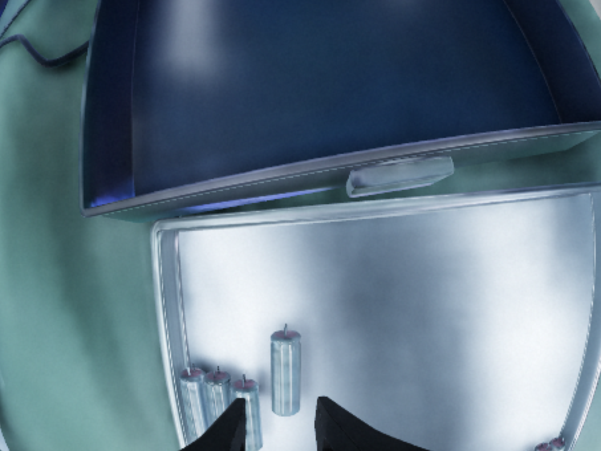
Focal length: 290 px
L/R of the point at x=541, y=27 w.r.t. gripper ... right
the point at x=94, y=386 L/R of the fingertips ... left
gripper-frame vertical shift to the dark blue tray near x=259, y=64 (cm; use signs: + is down) ... -13.8
the capacitor near x=285, y=393 left-right offset from the jaws (cm; positive means right) ... 0.4
sideways offset of the dark blue tray near x=259, y=64 from fingertips (cm; count right as positive) ... -0.8
the point at x=541, y=27 vertical displacement from end effector boresight, wrist camera (cm; use signs: + is down) ... -16.7
remaining TCP advance to the capacitor near x=285, y=393 (cm) ... 3.0
